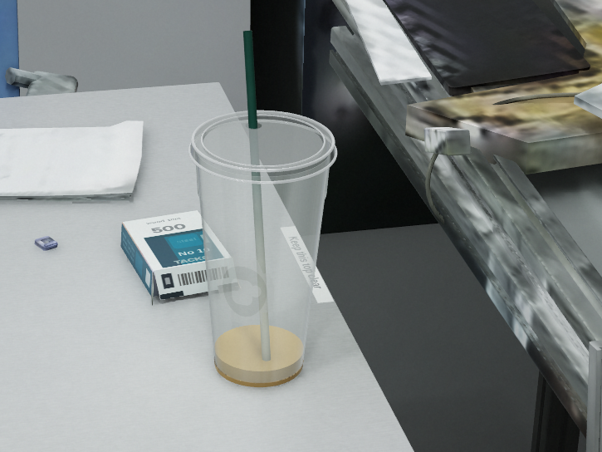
the spot at pixel (12, 144) range from camera ... 5.1 ft
farther object (the spot at pixel (579, 224) | the drinking straw located at (247, 45)) ... The spot at pixel (579, 224)
the spot at pixel (252, 127) camera depth ... 3.9 ft
the spot at pixel (117, 135) distance to camera ... 5.1 ft
depth to the spot at pixel (175, 271) ... 4.3 ft
distant one of the spot at pixel (40, 128), the spot at pixel (289, 380) ... The spot at pixel (40, 128)
